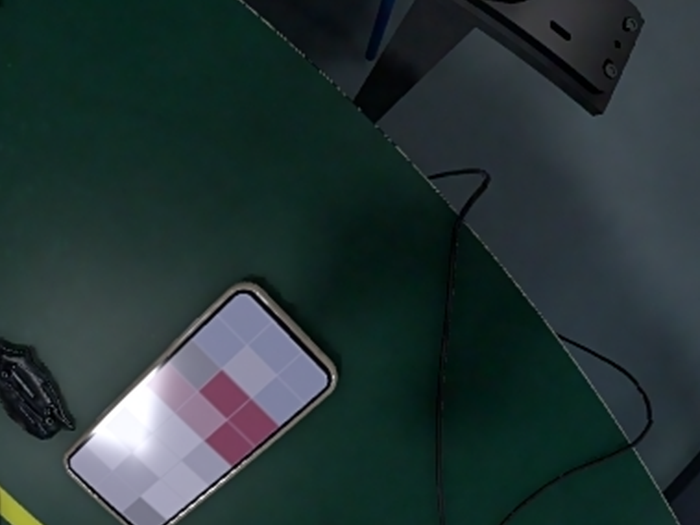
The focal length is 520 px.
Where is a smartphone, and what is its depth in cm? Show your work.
Position in the image: (180, 426)
Edge pixels: (149, 366), (247, 463)
Apparent size = √((247 − 149)² + (463 − 366)²) = 138 px
Real size ≈ 8.0 cm
Distance = focal length × real size / apparent size = 520 × 8.0 / 138 = 30.1 cm
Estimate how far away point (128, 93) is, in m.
0.264
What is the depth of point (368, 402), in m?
0.301
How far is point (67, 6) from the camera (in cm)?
25.2
